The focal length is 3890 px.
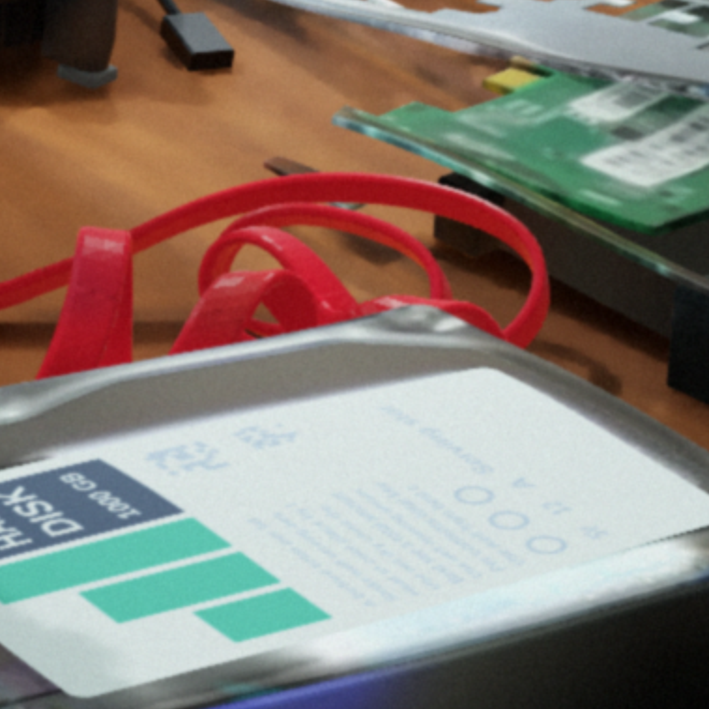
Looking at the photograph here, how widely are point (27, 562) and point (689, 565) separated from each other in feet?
0.285

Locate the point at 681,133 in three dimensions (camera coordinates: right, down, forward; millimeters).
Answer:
(59, -40, 704)

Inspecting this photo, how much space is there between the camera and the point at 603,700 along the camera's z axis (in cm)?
50.2

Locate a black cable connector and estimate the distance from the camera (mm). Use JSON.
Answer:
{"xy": [201, 42], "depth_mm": 775}

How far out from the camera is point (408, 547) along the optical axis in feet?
1.646

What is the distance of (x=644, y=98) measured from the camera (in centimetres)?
71.8

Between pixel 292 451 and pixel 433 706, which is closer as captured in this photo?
pixel 433 706

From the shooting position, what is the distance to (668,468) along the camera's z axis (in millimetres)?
530

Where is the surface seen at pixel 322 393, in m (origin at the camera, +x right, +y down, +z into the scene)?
(-0.004, 0.005, 0.543)

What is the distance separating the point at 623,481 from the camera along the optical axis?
1.719 feet

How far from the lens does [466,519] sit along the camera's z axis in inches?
20.08

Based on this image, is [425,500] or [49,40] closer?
[425,500]

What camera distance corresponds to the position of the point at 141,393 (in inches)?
21.28

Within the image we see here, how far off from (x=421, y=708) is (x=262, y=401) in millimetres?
71

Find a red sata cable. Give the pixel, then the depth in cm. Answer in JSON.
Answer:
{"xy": [266, 204], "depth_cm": 67.3}

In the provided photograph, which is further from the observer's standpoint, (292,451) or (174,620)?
(292,451)

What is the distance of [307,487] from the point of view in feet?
1.682

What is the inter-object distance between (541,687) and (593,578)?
17 millimetres

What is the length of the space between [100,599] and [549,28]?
11.48 inches
